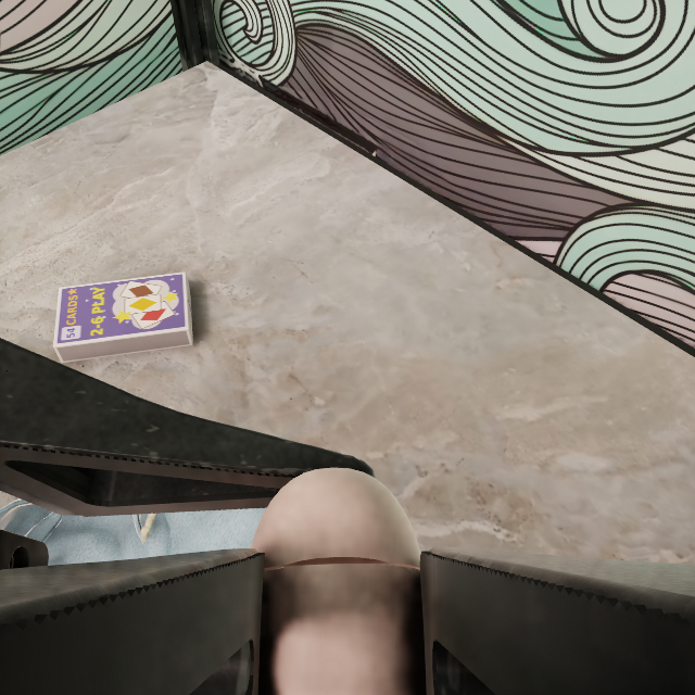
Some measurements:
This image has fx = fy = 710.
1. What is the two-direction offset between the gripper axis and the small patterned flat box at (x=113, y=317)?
Left: 15.8cm, then up: 0.8cm
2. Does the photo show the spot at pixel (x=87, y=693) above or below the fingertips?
Below
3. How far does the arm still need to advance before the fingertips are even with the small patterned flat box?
Approx. 39.8cm
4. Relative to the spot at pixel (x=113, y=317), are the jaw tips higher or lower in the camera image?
Lower
